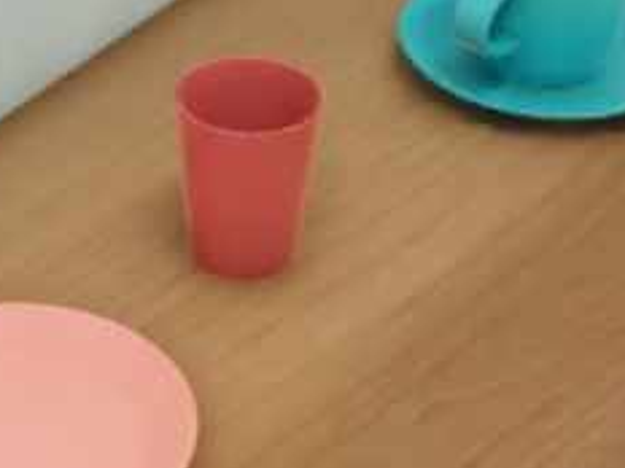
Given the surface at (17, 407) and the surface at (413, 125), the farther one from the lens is the surface at (413, 125).
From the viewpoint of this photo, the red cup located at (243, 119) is sixty-three centimetres away.
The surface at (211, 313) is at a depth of sixty-one centimetres.
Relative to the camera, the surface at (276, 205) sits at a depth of sixty centimetres.
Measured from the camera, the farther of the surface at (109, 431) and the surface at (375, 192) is the surface at (375, 192).
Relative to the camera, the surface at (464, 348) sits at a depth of sixty centimetres.
